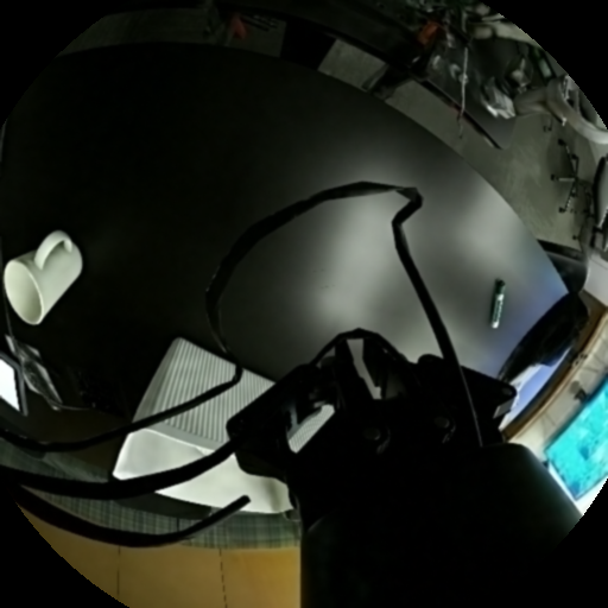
Please tell me if, in the camera image, the end effector must shift up or down to be aimed at the white mug seen at [32, 285].
Answer:
Up.
Please tell me if, in the camera image, the end effector must shift up or down to be aimed at point [310, 348].
Answer:
Down.
Please tell me if, in the camera image, the end effector must shift up or down to be aimed at point [306, 112].
Answer:
Up.
Which side would I find the white mug seen at [32, 285] on relative to my fingers, left or right?
Answer:
Left.
gripper has to go left to reach point [310, 348]? Answer yes or no.
Answer:
Yes.
Give the distance from the end effector fingertips to point [369, 306].
Answer:
7.8 in.
In gripper-forward terms, how far away is the white mug seen at [32, 285] from the tips?
Answer:
0.6 in.
How far left/right must the TCP travel to sit in line with point [306, 112]?
Answer:
Left 1.3 in.
